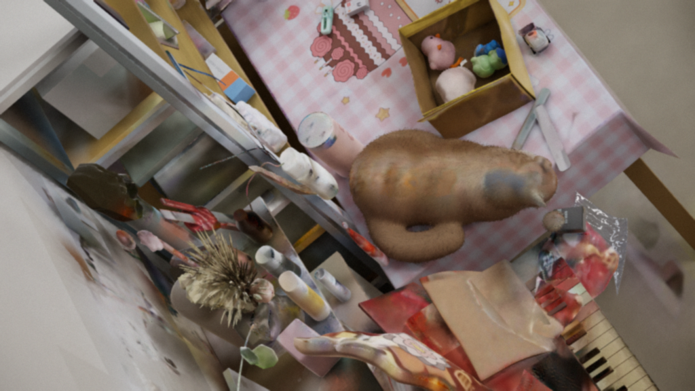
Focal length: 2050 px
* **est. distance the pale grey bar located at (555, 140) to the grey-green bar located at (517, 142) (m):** 0.08
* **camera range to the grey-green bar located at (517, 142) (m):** 4.14
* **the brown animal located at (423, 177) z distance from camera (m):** 4.09
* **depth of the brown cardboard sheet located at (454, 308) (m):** 3.97
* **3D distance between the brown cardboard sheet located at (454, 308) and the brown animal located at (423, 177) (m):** 0.29
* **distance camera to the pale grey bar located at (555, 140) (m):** 4.10
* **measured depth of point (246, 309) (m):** 3.64
